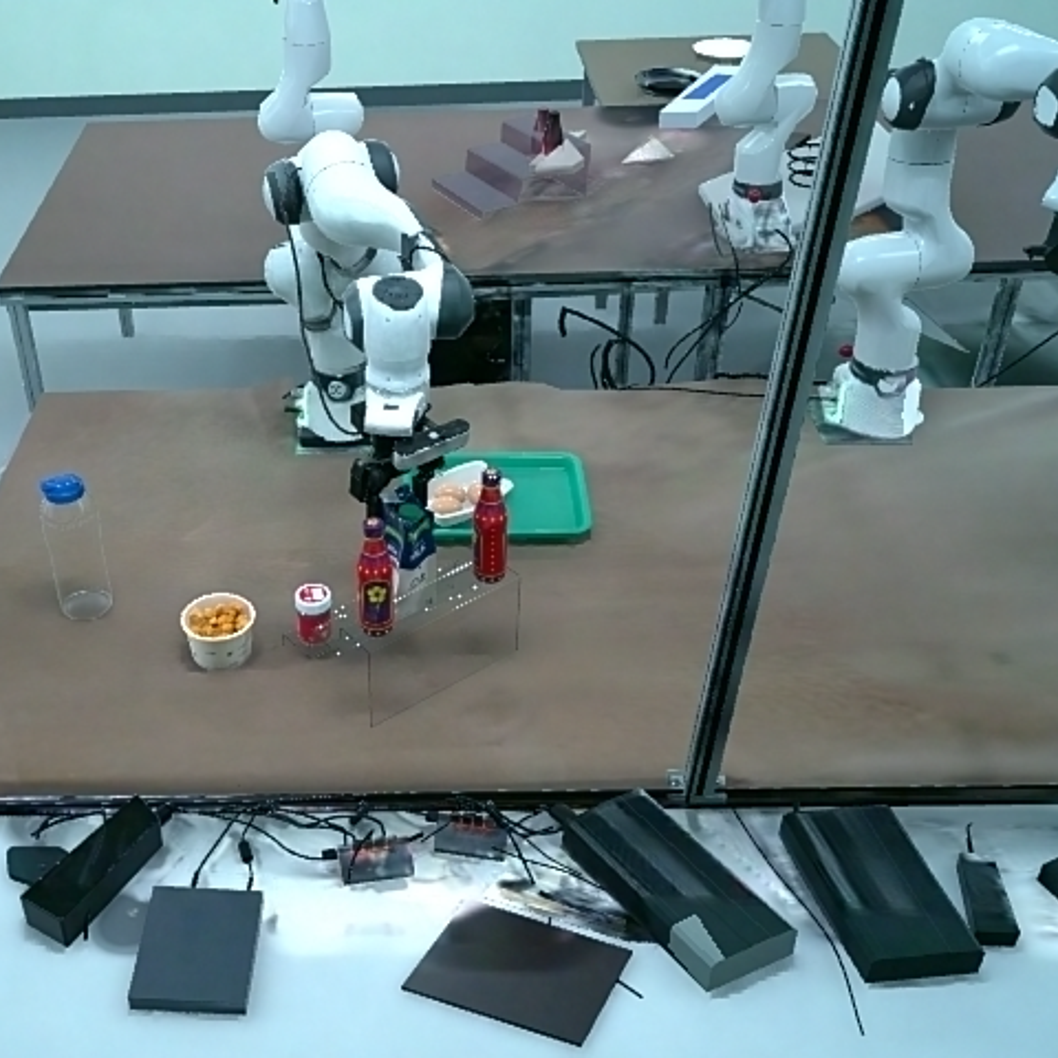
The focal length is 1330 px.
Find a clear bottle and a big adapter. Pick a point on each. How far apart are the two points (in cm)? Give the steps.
Clear bottle: at (67, 541), depth ≈ 210.7 cm
Big adapter: at (62, 907), depth ≈ 166.5 cm
Difference across the image ≈ 46.2 cm
Depth difference = 210.7 - 166.5 = 44.2 cm
Distance = sqrt(difference across the image^2 + depth difference^2) = sqrt(46.2^2 + 44.2^2) = 63.9 cm
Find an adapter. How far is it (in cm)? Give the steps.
Pixel: (995, 931)
Opposite edges: (967, 853), (1001, 947)
Size in the image = sqrt((1001 - 967)^2 + (947 - 853)^2) = 100 px
Physical size ≈ 12.7 cm
Distance from the camera = focal length * physical size / size in the image = 1330 * 12.7 / 100 = 168.9 cm
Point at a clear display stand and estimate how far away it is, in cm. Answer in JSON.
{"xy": [400, 666], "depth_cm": 194.3}
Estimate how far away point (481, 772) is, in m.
1.89
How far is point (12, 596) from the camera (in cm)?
227.0
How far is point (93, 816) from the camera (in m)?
1.86
